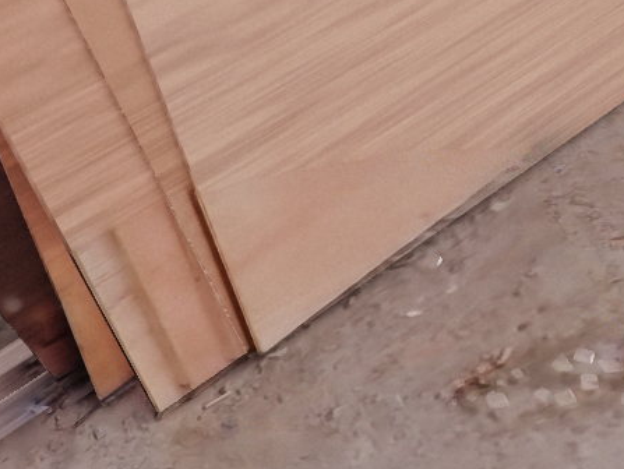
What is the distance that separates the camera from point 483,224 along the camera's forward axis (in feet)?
8.222

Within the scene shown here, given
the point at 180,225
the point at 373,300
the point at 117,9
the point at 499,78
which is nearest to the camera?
the point at 117,9

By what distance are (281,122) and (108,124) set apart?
0.332 metres

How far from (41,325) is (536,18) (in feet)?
3.866

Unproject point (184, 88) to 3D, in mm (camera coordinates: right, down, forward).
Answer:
(-212, -243, 2108)

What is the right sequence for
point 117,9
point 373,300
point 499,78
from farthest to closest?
1. point 499,78
2. point 373,300
3. point 117,9

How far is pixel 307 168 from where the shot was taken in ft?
7.493

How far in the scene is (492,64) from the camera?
252.6 cm

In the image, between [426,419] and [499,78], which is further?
[499,78]

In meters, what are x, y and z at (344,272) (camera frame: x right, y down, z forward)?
(0.060, 0.072, 2.368)

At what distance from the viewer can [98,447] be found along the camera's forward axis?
215.9 cm

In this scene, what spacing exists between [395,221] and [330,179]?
0.185 meters

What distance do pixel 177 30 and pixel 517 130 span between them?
830 millimetres

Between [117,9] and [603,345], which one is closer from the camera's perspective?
[117,9]

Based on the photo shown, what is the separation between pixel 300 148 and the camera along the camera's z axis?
2.268 m

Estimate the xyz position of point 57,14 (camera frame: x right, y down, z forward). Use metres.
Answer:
(-0.396, -0.343, 1.975)

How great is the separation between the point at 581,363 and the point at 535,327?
0.397 ft

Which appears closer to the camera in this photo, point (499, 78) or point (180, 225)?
point (180, 225)

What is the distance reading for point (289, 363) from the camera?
7.409 ft

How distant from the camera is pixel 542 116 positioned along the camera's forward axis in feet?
8.640

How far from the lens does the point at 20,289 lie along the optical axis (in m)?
2.143

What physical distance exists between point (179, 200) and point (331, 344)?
393 millimetres

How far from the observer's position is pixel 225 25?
2.139m
